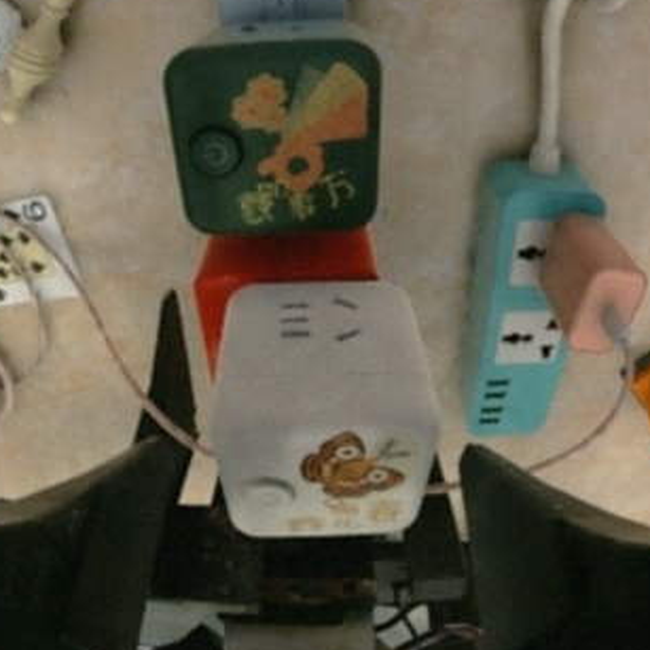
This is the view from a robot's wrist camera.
1. Which one is farther, camera-wise: the pink plug at (591, 312) or the teal socket strip at (504, 293)?
the teal socket strip
2. Which one is farther, camera-wise: the spot at (83, 197) or the spot at (642, 53)?
the spot at (83, 197)
3. Which one is farther, camera-wise: the spot at (299, 17) or the white cube socket at (354, 375)?
the spot at (299, 17)
4. Which one is farther, camera-wise: the spot at (195, 246) or the spot at (51, 576)?
the spot at (195, 246)
5. Along the viewing direction, how far away is the spot at (176, 98) in m?
~0.125 m
6. depth of the spot at (231, 456)
Measure in m.
~0.122 m
7. Estimate how far the spot at (51, 576) lies from the pink plug at (591, 312) in the physical scene. Measure in m.
~0.193 m
8. need distance the teal socket strip at (504, 293) to the white cube socket at (354, 375)
Measure in m.
~0.134 m
